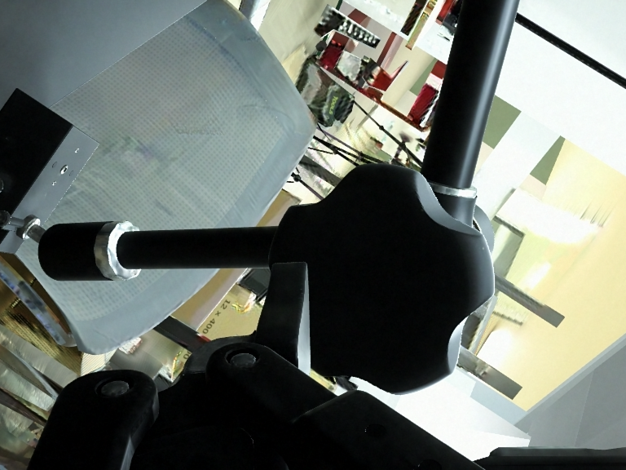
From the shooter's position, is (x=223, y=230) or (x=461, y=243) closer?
(x=461, y=243)

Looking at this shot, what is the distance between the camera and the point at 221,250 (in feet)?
1.142

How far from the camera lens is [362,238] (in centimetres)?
22.0

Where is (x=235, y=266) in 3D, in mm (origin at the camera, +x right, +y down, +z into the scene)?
(-37, 15, 351)

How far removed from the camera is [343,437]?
88mm

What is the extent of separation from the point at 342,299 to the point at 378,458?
141mm

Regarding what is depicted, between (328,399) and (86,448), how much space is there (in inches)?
1.27

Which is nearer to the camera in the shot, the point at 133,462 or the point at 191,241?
the point at 133,462

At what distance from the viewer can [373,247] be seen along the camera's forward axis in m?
0.218

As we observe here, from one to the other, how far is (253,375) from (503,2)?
0.191m

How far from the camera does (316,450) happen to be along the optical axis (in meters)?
0.090

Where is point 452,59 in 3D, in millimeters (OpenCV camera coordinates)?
(51, -63, 262)

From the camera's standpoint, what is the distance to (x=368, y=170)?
0.220m

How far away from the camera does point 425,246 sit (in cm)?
21.2

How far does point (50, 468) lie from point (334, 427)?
0.117 feet

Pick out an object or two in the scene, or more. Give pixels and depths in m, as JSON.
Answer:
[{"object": "knob", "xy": [390, 228], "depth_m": 0.215}]

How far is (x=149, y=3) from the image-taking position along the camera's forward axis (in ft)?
1.519
